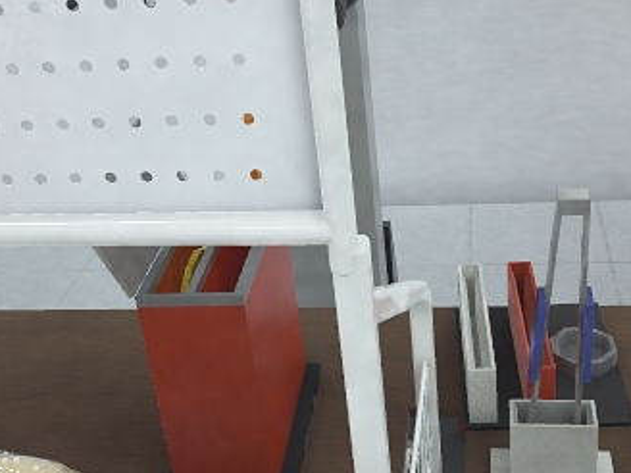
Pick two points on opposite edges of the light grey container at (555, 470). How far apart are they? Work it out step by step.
Real size: about 9.0 cm
Opposite edges: (490, 462), (611, 462)
Size in the image = 611 - 490 = 121 px
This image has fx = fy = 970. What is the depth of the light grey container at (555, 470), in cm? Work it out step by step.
Depth = focal length * real size / size in the image = 970 * 9.0 / 121 = 72.1 cm
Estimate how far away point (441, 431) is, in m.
1.657
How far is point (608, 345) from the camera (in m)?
0.842
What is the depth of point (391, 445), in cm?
77.9
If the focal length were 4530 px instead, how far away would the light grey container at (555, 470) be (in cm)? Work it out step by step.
Depth = focal length * real size / size in the image = 4530 * 9.0 / 121 = 336.9 cm
